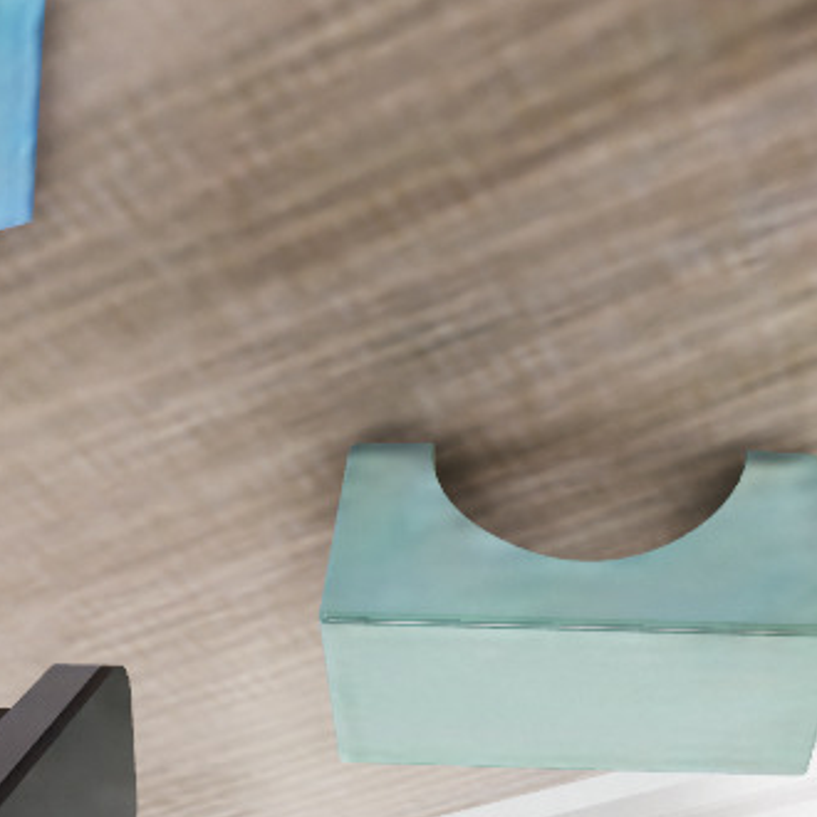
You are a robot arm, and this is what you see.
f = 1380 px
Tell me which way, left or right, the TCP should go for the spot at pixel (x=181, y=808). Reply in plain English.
Measured against the claw, the spot at pixel (x=181, y=808) lies left.
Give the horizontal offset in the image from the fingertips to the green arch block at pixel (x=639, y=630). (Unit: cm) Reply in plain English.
Compared with the fingertips, the green arch block at pixel (x=639, y=630) sits off to the side by 1.2 centimeters right.
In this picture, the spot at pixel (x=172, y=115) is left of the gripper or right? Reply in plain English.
Compared with the jaws, the spot at pixel (x=172, y=115) is off to the left.
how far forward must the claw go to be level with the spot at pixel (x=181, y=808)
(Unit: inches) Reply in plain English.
Ignoring sideways offset, the spot at pixel (x=181, y=808) is ahead of the fingertips along the gripper's axis by 3.1 inches.
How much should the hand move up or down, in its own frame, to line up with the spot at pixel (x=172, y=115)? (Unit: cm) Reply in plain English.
In gripper coordinates, the vertical correction needed to align with the spot at pixel (x=172, y=115) is 6.7 centimeters up.
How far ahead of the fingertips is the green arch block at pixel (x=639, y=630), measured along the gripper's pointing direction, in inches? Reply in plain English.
The gripper's remaining advance to be level with the green arch block at pixel (x=639, y=630) is 0.2 inches.
